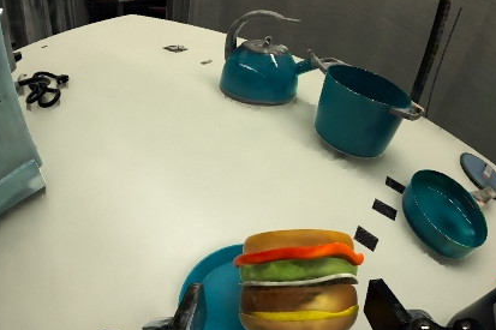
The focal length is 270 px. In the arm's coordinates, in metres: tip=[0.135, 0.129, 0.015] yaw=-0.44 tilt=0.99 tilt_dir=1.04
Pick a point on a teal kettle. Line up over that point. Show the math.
Teal kettle: at (258, 72)
Spot straight below the gripper: (274, 305)
Error right in the image ≈ -0.016 m
Error up in the image ≈ 0.290 m
Image right, in the arm's axes = (cos(yaw), sin(yaw)) = (cos(-0.44), sin(-0.44)) = (0.905, -0.426)
Image up, in the arm's axes = (-sin(yaw), cos(yaw)) = (0.426, 0.905)
Move = error right × image right + error up × image up = -0.016 × (0.905, -0.426) + 0.290 × (0.426, 0.905) = (0.109, 0.269) m
New position = tip + move = (0.135, 0.129) + (0.109, 0.269) = (0.244, 0.398) m
Distance to move = √(0.109² + 0.269²) = 0.290 m
Lined up before moving (within 0.02 m)? 0.290 ≥ 0.02, so no
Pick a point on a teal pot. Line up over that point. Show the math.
Teal pot: at (348, 113)
Spot straight below the gripper: (274, 305)
Error right in the image ≈ 0.082 m
Error up in the image ≈ 0.191 m
Image right, in the arm's axes = (cos(yaw), sin(yaw)) = (cos(-0.44), sin(-0.44)) = (0.905, -0.426)
Image up, in the arm's axes = (-sin(yaw), cos(yaw)) = (0.426, 0.905)
Move = error right × image right + error up × image up = 0.082 × (0.905, -0.426) + 0.191 × (0.426, 0.905) = (0.156, 0.138) m
New position = tip + move = (0.135, 0.129) + (0.156, 0.138) = (0.291, 0.267) m
Distance to move = √(0.156² + 0.138²) = 0.208 m
Lined up before moving (within 0.02 m)? 0.208 ≥ 0.02, so no
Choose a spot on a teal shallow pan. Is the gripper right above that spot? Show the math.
Teal shallow pan: at (437, 207)
Spot straight below the gripper: (274, 305)
Error right in the image ≈ 0.205 m
Error up in the image ≈ 0.114 m
Image right, in the arm's axes = (cos(yaw), sin(yaw)) = (cos(-0.44), sin(-0.44)) = (0.905, -0.426)
Image up, in the arm's axes = (-sin(yaw), cos(yaw)) = (0.426, 0.905)
Move = error right × image right + error up × image up = 0.205 × (0.905, -0.426) + 0.114 × (0.426, 0.905) = (0.234, 0.016) m
New position = tip + move = (0.135, 0.129) + (0.234, 0.016) = (0.369, 0.145) m
Distance to move = √(0.234² + 0.016²) = 0.235 m
Lined up (within 0.02 m)? 0.235 ≥ 0.02, so no
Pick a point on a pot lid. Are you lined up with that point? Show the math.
Pot lid: at (482, 177)
Spot straight below the gripper: (274, 305)
Error right in the image ≈ 0.351 m
Error up in the image ≈ 0.183 m
Image right, in the arm's axes = (cos(yaw), sin(yaw)) = (cos(-0.44), sin(-0.44)) = (0.905, -0.426)
Image up, in the arm's axes = (-sin(yaw), cos(yaw)) = (0.426, 0.905)
Move = error right × image right + error up × image up = 0.351 × (0.905, -0.426) + 0.183 × (0.426, 0.905) = (0.396, 0.016) m
New position = tip + move = (0.135, 0.129) + (0.396, 0.016) = (0.531, 0.145) m
Distance to move = √(0.396² + 0.016²) = 0.396 m
Lined up (within 0.02 m)? 0.396 ≥ 0.02, so no
